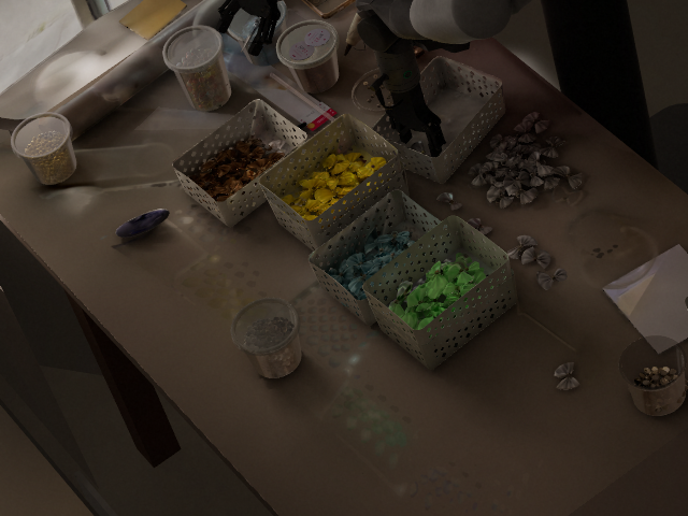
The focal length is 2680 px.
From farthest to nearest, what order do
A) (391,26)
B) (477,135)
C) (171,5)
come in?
(171,5) > (477,135) > (391,26)

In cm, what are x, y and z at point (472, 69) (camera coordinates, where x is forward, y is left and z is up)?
(410.8, -19.7, 29.0)

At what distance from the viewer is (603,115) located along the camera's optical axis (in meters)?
4.212

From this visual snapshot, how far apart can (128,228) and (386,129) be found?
1.389 feet

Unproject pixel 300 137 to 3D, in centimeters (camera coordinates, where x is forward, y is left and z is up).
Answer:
(411.6, 6.7, 18.6)

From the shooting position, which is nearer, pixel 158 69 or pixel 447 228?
pixel 447 228

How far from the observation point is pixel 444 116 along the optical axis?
4139 mm

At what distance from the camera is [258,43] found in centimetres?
405.1

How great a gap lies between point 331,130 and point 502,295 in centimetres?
41.1

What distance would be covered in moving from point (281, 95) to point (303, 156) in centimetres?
24.0

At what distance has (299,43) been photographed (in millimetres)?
4202

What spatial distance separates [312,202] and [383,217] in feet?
0.368

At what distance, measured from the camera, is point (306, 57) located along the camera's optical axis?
417.8 cm

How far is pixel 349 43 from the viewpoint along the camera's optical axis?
425.1 cm

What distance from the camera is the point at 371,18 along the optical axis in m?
3.856

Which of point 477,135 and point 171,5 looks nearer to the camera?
point 477,135

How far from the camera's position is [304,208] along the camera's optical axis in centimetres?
402.3
